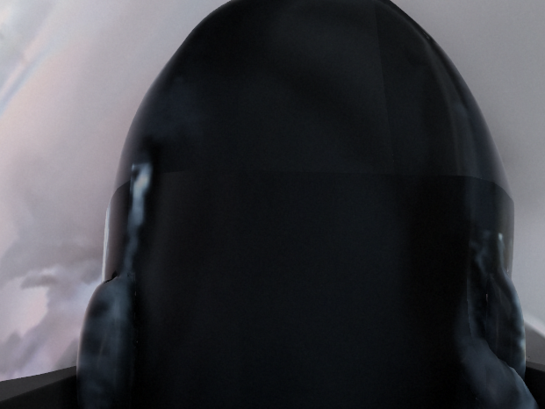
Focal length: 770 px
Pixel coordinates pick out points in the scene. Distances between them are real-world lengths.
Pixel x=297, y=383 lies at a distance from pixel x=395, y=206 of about four centimetres.
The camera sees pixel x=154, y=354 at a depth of thirteen centimetres.
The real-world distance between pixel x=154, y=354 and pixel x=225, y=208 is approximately three centimetres.
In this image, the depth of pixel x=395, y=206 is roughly fourteen centimetres.
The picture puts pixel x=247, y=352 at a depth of thirteen centimetres.
